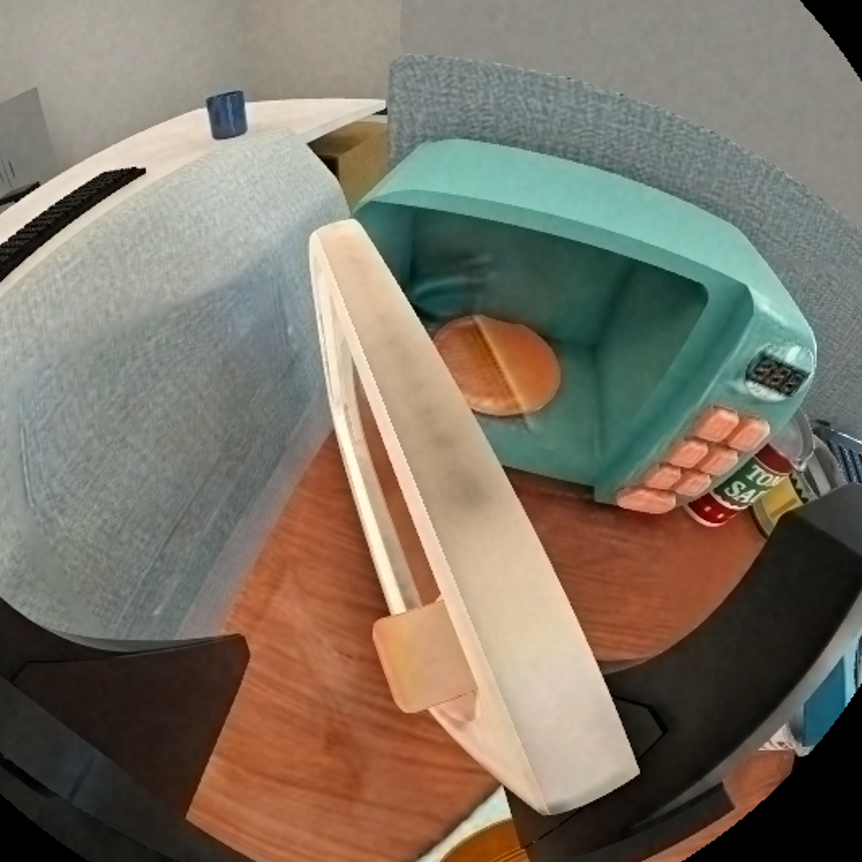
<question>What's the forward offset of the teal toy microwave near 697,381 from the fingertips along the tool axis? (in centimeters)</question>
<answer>Estimated 3.4 cm.</answer>
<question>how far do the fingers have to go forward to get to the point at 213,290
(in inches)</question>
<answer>Approx. 6.4 in.</answer>
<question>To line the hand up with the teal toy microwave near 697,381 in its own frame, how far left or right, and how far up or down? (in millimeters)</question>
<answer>The in-plane displacement from the gripper axis to the teal toy microwave near 697,381 amounts to 133 mm to the right and 83 mm up.</answer>
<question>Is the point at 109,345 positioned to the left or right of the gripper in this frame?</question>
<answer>From what I can see, left.</answer>
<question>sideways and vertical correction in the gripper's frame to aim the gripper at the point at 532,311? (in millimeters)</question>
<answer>To center the point at 532,311 on the tool axis, the gripper moves 104 mm to the right and 103 mm up.</answer>
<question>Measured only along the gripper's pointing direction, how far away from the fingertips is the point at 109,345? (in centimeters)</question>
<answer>That'd be 10.0 cm.</answer>
